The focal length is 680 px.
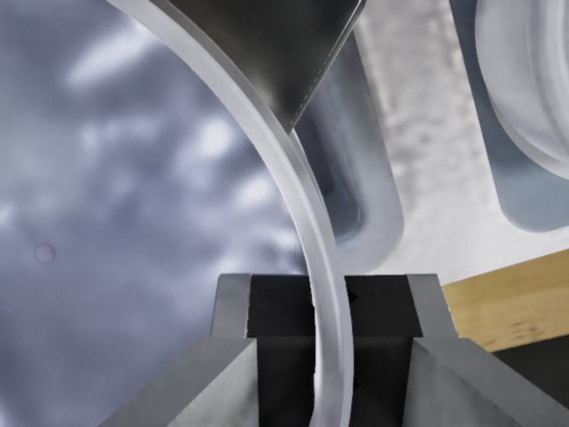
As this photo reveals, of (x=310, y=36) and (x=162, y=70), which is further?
(x=162, y=70)

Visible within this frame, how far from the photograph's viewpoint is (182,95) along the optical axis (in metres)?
0.14

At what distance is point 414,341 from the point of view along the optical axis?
90 mm

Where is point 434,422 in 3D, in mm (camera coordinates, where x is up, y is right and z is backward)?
(-28, 20, -91)

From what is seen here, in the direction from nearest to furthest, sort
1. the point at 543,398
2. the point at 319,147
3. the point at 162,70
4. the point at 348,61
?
the point at 543,398, the point at 162,70, the point at 348,61, the point at 319,147

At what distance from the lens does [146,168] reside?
0.14 m

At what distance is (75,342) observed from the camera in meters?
0.15

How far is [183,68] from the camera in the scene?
137mm

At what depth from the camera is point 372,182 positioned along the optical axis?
284 millimetres

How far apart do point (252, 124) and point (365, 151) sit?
0.666ft

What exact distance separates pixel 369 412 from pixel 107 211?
0.07 meters

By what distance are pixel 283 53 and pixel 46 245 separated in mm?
84

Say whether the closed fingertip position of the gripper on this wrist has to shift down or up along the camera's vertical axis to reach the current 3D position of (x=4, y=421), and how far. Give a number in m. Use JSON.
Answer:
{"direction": "down", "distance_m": 0.033}

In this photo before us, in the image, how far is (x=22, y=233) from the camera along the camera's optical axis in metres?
0.15

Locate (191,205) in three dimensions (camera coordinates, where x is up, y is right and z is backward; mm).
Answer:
(2, -20, -144)

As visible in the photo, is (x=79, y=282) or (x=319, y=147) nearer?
(x=79, y=282)

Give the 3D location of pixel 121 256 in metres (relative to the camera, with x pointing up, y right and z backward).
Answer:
(-0.009, -0.035, -0.147)

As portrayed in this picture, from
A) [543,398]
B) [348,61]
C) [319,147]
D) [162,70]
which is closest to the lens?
[543,398]

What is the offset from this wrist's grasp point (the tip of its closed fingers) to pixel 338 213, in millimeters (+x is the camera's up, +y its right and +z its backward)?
(14, 19, -213)

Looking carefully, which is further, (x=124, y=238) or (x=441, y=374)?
(x=124, y=238)

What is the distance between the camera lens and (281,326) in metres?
0.09

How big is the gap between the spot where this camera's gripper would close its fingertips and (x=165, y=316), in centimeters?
5.1

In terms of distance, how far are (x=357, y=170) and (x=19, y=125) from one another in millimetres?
167

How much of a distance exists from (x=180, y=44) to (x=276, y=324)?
0.129 feet

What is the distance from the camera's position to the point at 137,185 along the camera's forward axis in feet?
0.47

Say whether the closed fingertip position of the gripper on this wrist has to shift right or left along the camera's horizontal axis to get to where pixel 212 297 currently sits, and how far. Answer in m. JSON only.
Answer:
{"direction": "left", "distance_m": 0.022}
